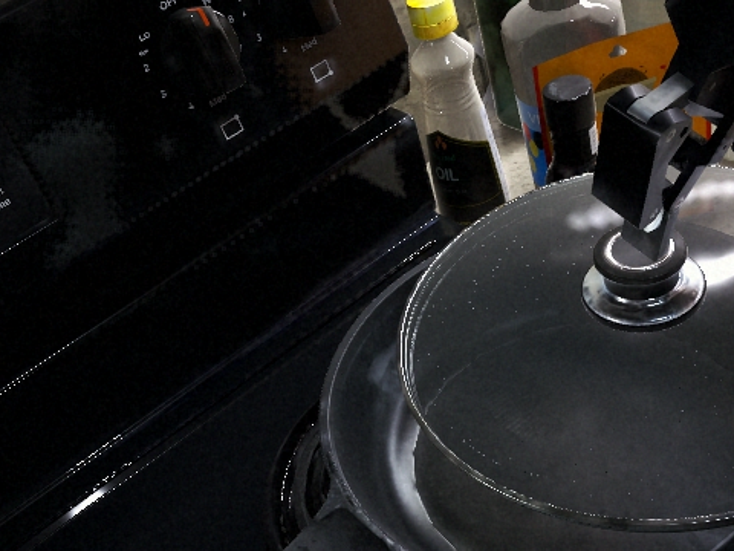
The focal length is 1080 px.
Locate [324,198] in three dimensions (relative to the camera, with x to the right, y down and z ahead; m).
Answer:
(-0.029, -0.053, 0.744)

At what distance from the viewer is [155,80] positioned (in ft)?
2.080

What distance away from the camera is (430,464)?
2.004 feet

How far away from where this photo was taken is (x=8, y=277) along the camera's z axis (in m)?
0.605

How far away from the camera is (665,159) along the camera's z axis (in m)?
0.419

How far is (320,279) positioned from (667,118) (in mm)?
397

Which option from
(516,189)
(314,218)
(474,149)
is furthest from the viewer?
(516,189)

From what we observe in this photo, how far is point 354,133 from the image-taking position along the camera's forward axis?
2.520 feet

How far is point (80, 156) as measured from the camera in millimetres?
617

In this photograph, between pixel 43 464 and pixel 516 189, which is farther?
pixel 516 189

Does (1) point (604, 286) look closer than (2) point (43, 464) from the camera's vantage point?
Yes

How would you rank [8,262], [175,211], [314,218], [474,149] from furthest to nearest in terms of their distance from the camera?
1. [474,149]
2. [314,218]
3. [175,211]
4. [8,262]

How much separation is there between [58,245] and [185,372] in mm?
145

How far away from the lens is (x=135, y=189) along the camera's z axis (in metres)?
0.637

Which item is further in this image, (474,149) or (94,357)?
(474,149)

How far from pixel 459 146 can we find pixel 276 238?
0.186 meters

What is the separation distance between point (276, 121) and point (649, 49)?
26.8 centimetres

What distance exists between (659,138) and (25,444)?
442 millimetres

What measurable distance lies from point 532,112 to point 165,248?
0.290m

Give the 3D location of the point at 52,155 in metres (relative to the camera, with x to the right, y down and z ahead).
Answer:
(-0.179, -0.068, 0.608)

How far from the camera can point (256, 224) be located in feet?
2.350

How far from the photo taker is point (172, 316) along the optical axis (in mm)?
699

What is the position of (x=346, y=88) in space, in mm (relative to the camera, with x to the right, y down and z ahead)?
(-14, -122, 704)
